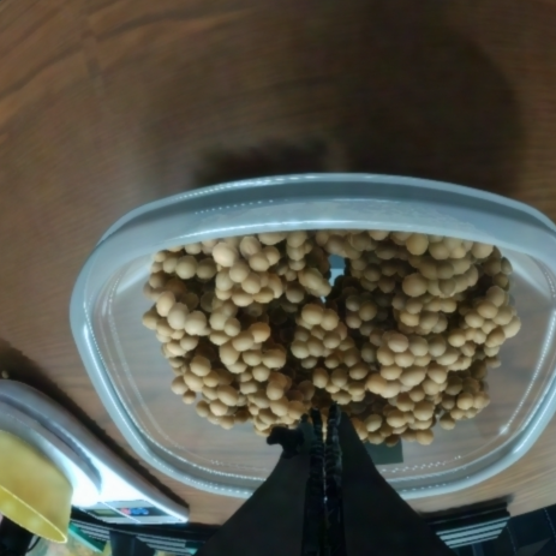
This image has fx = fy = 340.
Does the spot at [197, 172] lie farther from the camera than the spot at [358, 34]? Yep.
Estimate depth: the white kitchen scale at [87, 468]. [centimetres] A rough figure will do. Around 22 centimetres.
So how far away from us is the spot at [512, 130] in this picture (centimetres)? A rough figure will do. Around 12 centimetres.
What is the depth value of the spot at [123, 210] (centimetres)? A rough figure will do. Around 15 centimetres.
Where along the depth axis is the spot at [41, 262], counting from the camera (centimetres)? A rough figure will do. Around 17 centimetres.
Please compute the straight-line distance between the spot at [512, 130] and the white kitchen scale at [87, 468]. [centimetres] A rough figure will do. Around 35 centimetres.
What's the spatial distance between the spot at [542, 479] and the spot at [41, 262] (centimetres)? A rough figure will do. Around 45 centimetres.
